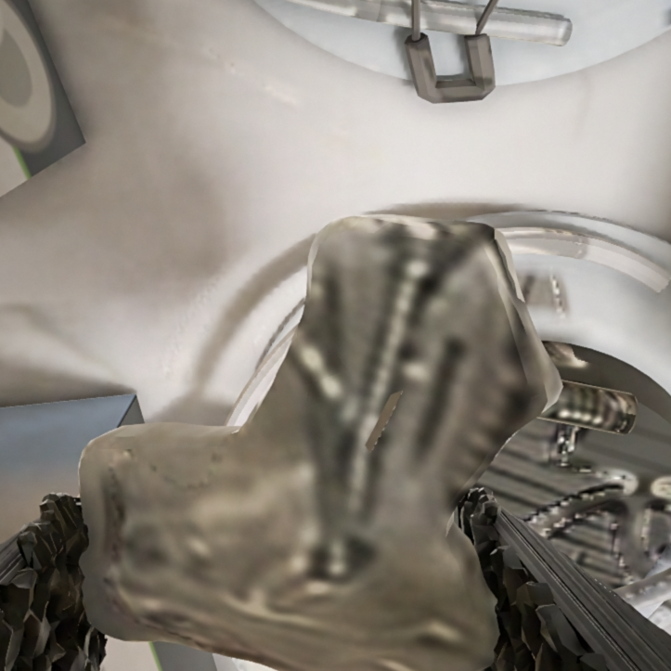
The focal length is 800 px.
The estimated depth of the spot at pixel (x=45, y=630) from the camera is 7.2 centimetres.
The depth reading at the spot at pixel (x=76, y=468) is 15.5 centimetres.
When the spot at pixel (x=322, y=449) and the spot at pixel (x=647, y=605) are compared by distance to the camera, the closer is the spot at pixel (x=322, y=449).
